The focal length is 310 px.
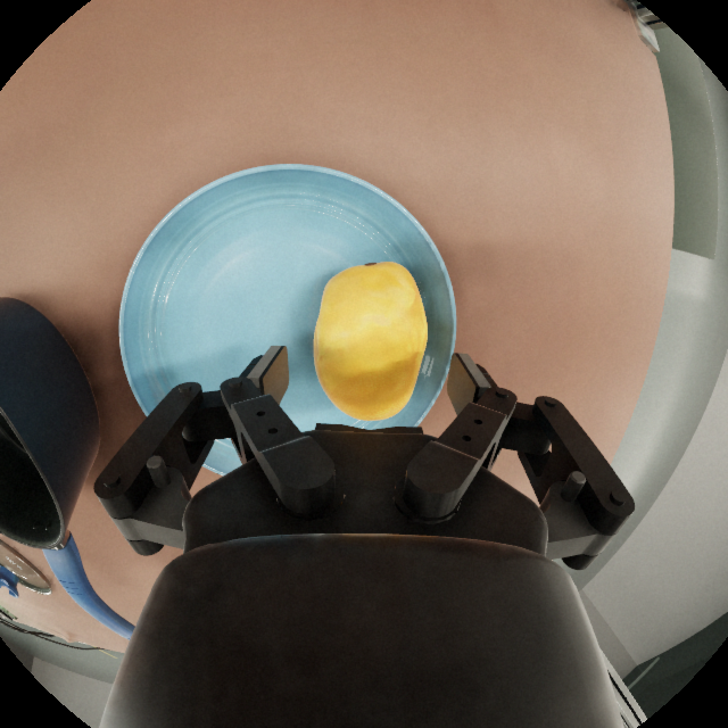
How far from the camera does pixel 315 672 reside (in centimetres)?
1.4

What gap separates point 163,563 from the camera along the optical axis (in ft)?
0.833

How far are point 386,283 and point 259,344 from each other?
8.5cm

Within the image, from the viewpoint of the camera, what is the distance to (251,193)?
13.9 centimetres

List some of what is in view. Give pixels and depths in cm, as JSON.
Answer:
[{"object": "yellow potato", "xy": [385, 345], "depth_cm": 15.1}]

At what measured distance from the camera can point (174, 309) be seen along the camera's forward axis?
160 mm

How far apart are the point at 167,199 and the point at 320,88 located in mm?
109

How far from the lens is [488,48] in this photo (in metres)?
0.131

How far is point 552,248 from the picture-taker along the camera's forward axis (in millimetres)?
212

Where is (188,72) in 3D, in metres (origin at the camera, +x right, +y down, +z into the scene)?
(-0.102, -0.169, 0.104)

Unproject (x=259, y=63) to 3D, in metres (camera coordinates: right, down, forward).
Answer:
(-0.060, -0.174, 0.114)

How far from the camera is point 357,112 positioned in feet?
0.467

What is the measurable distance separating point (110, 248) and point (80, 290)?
3.7 centimetres

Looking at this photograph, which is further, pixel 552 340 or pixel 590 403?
pixel 590 403

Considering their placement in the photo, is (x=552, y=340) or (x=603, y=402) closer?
(x=552, y=340)

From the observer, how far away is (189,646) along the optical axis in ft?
0.053

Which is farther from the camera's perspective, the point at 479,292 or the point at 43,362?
the point at 479,292

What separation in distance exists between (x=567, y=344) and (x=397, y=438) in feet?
0.855
